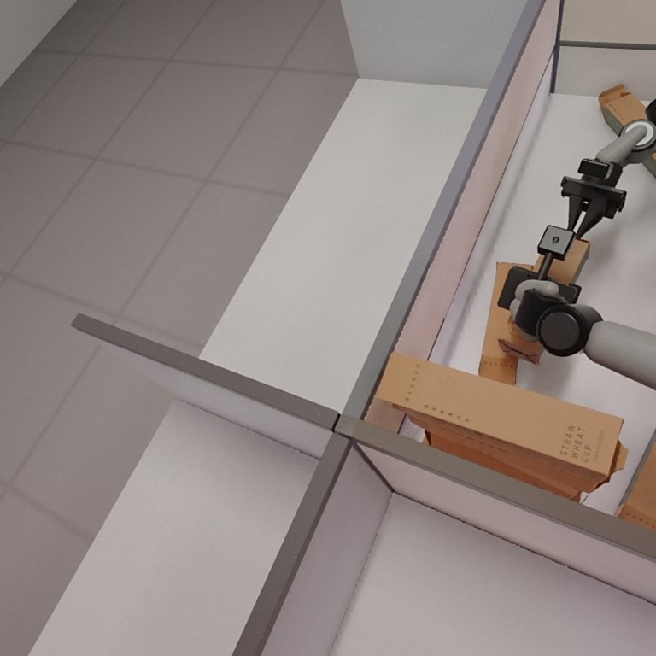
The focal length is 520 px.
1. Guess how far the surface at x=588, y=286 is from the lens. Answer in cm.
102.4 cm.
2. Guess how far the stacked carton at x=481, y=398 is from the lens. Answer in cm.
58.4 cm.
3. Guess how far the surface at x=489, y=300 is from the lens. Answer in cm.
106.8 cm.
4. Guess how far the surface at x=185, y=282 is from the lens. Answer in cm.
231.2 cm.
5. Guess how far the surface at x=138, y=304 is from the lens. Answer in cm.
232.6 cm.
6. Guess how far the surface at x=44, y=558 is from the lens. Answer in cm.
188.3 cm.
